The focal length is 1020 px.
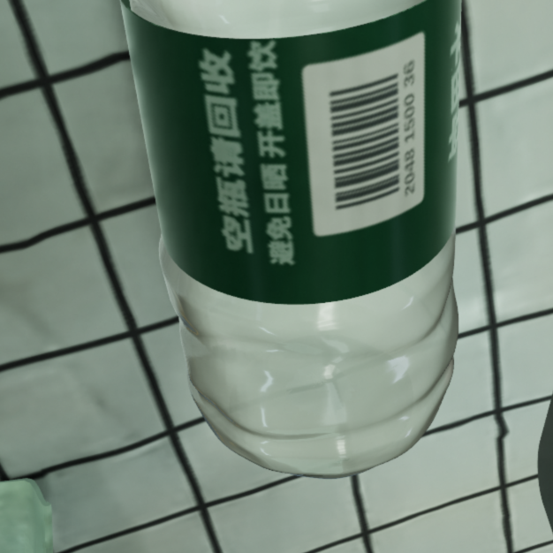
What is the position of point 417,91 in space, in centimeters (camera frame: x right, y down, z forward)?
(2.3, -3.1, 17.1)

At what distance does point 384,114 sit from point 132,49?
4.6cm

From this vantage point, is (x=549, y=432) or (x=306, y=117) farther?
(x=306, y=117)

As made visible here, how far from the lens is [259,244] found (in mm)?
182

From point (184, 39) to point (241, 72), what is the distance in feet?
0.036

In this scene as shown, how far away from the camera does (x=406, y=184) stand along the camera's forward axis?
0.181m

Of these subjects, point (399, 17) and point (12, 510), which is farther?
point (12, 510)

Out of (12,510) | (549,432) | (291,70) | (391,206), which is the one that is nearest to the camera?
(549,432)

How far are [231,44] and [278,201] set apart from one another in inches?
1.18

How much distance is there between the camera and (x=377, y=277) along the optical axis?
18.9cm

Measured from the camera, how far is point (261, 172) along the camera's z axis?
0.566 ft

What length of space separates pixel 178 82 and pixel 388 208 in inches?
1.69

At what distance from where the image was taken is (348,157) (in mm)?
171

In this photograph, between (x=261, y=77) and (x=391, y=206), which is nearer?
(x=261, y=77)

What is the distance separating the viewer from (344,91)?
0.164m

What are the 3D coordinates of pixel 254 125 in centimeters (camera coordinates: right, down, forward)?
(-0.4, -2.5, 16.7)

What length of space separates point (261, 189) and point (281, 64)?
0.95 inches

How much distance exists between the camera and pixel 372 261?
186 millimetres

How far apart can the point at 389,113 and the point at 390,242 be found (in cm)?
2.6

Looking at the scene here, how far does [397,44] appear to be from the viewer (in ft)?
0.535

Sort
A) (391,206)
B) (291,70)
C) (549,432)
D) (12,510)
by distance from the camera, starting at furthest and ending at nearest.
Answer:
1. (12,510)
2. (391,206)
3. (291,70)
4. (549,432)

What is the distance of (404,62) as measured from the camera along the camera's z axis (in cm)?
16.6

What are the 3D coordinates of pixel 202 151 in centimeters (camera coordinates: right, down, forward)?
(-1.3, -2.2, 17.5)
